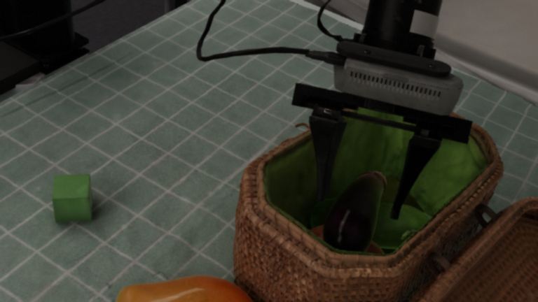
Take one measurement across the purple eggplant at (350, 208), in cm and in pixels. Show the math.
Physical size ≈ 4.0 cm
Opposite edges: (332, 203), (377, 215)
Apparent size = sqrt((377 - 332)^2 + (215 - 203)^2) = 47 px
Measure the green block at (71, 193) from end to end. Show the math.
Physical size ≈ 4.6 cm
Opposite edges: (71, 174), (73, 221)
Apparent size = sqrt((73 - 71)^2 + (221 - 174)^2) = 47 px
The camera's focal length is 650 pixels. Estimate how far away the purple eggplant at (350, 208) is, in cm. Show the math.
Distance = focal length * physical size / apparent size = 650 * 4.0 / 47 = 55.3 cm
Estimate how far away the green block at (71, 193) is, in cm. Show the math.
Distance = focal length * physical size / apparent size = 650 * 4.6 / 47 = 63.6 cm
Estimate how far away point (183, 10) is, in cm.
99.1
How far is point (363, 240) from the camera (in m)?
0.53
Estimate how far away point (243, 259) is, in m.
0.56
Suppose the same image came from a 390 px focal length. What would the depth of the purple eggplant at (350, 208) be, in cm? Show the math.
Distance = focal length * physical size / apparent size = 390 * 4.0 / 47 = 33.2 cm
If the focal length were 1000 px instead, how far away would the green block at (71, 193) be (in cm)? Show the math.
Distance = focal length * physical size / apparent size = 1000 * 4.6 / 47 = 97.9 cm
